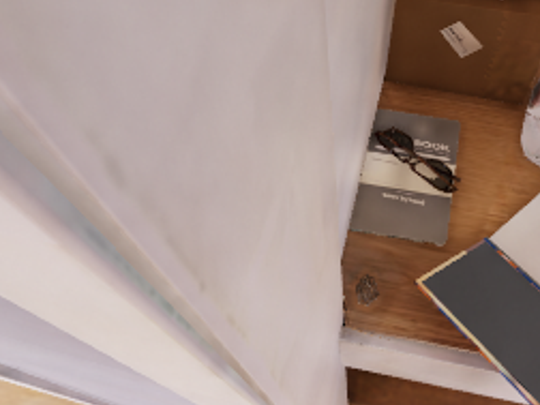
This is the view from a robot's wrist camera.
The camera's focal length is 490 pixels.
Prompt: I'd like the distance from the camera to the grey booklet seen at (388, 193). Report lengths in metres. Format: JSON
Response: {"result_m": 0.655}

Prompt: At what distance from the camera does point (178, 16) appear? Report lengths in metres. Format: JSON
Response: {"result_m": 0.115}

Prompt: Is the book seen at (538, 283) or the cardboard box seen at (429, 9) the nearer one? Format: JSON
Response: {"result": "book"}

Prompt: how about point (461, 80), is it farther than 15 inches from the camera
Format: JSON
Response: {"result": true}

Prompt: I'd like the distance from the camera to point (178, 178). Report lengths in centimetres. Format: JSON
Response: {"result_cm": 13.2}

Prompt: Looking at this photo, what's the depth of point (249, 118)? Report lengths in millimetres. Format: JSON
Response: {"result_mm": 167}

